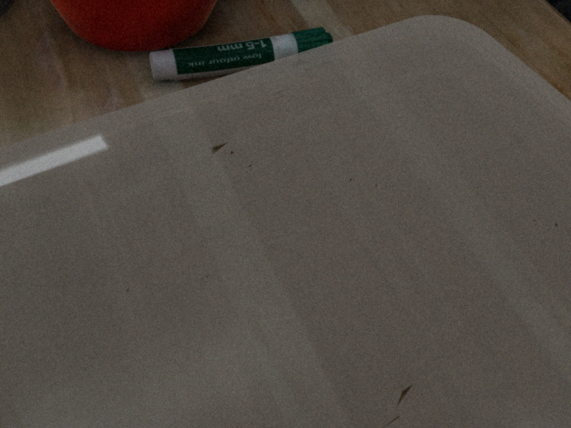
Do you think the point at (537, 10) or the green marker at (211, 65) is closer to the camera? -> The green marker at (211, 65)
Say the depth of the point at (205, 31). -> 46.8 cm
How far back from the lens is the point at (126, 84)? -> 42.8 cm
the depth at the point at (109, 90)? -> 42.4 cm
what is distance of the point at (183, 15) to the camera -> 43.0 cm
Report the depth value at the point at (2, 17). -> 46.2 cm
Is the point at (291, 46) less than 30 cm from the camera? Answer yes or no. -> No
